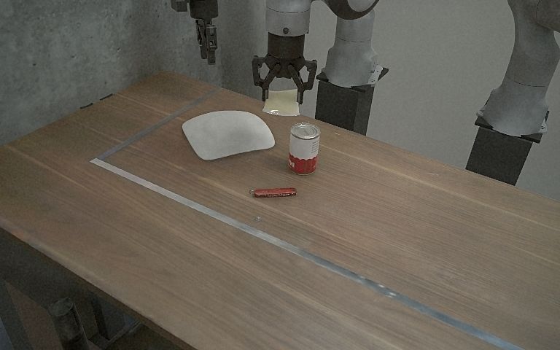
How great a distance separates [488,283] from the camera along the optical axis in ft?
2.833

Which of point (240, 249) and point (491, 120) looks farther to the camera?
point (491, 120)

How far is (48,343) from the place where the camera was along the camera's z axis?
36.02 inches

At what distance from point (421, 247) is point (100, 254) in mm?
603

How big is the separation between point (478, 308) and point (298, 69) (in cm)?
56.9

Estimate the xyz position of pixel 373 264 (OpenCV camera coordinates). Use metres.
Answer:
(0.173, 0.165, 0.888)

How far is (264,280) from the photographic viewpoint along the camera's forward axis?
0.844 m

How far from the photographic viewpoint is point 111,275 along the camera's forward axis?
0.836 m

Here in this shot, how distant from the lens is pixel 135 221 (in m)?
0.951

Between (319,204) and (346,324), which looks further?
(319,204)

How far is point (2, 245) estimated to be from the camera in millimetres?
1250

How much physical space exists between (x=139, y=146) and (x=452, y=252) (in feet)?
2.458

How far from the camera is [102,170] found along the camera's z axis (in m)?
1.082

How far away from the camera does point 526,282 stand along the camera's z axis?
0.869 m

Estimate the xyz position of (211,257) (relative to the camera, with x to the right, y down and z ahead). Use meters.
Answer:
(-0.126, 0.152, 0.881)

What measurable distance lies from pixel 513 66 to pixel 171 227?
3.105 ft

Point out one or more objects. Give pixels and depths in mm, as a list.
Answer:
- white plate (229,130): 1195 mm
- yellow sponge (277,99): 1062 mm

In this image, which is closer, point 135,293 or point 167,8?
point 135,293
